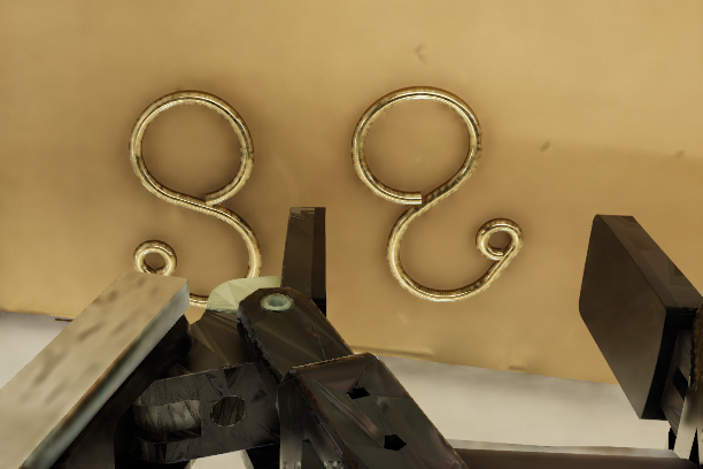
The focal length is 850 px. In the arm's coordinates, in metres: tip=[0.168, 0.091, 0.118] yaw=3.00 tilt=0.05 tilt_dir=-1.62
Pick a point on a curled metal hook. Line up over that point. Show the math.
Curled metal hook: pixel (393, 244)
Where the gripper would land: (412, 145)
Gap right in the picture ≈ -0.003 m
Gap up in the picture ≈ -0.031 m
Picture right, in the arm's axes = (cos(yaw), sin(yaw)) = (cos(3.00), sin(3.00)) = (-0.990, 0.141)
Picture up, in the arm's axes = (-sin(yaw), cos(yaw)) = (-0.141, -0.990)
Move = gap right × picture right + gap up × picture up = -0.003 × (-0.990, 0.141) + (-0.031) × (-0.141, -0.990) = (0.007, 0.030) m
Goal = tip + move = (0.168, 0.091) + (0.007, 0.030) = (0.175, 0.121) m
Distance to move = √(0.007² + 0.030²) = 0.031 m
Lined up to begin with (within 0.02 m)? 0.031 ≥ 0.02, so no
